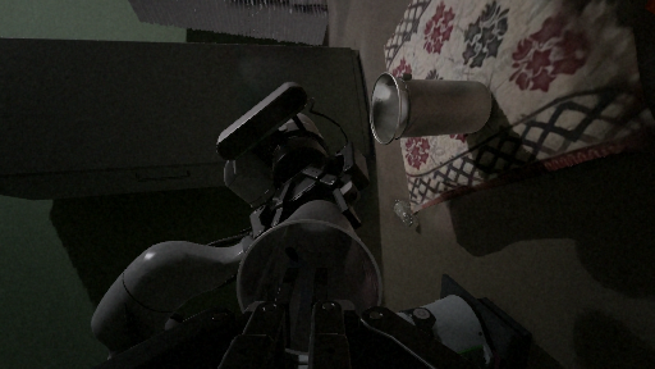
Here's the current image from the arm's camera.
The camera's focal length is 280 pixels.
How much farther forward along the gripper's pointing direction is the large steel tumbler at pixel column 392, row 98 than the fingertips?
It's 0.387 m.
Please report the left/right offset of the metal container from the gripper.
Estimate: 0.210 m right.
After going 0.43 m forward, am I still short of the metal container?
Nope
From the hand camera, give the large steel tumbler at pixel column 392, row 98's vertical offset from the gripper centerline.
Move 0.164 m up.
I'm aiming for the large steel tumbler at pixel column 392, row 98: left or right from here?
Right, as far as I can tell.
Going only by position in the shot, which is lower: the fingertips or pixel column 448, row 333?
In the shot, pixel column 448, row 333 appears lower than the fingertips.
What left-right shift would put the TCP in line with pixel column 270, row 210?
0.054 m left.
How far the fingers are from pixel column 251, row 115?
I'd put it at 0.218 m.
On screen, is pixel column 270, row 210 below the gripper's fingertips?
Nope.
